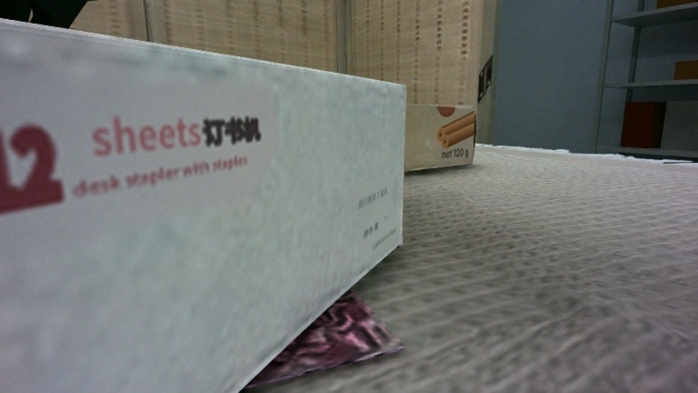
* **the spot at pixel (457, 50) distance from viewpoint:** 719 mm
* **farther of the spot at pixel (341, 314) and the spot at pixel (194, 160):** the spot at pixel (341, 314)
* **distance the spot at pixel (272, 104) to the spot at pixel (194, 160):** 19 mm
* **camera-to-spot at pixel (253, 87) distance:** 64 mm
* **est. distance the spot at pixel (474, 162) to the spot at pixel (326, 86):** 341 mm
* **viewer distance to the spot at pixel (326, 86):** 85 mm
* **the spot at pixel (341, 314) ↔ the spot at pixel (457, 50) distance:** 707 mm
